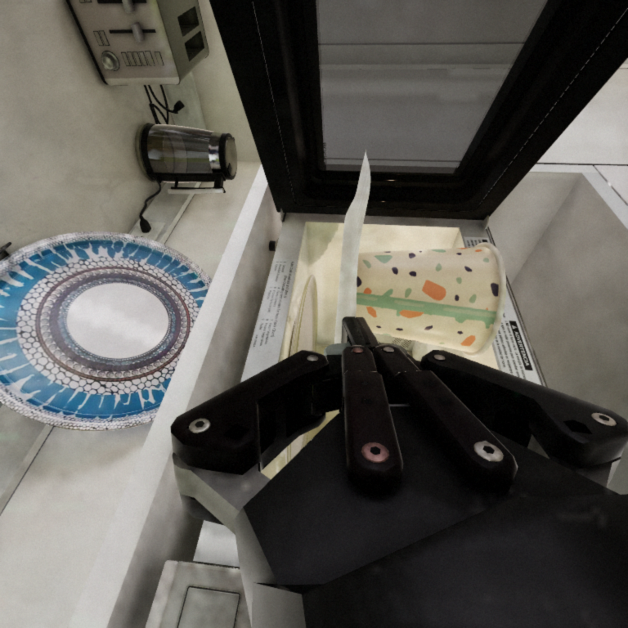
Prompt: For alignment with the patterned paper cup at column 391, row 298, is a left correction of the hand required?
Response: Nope

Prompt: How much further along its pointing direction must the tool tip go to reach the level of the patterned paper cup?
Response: 66 mm

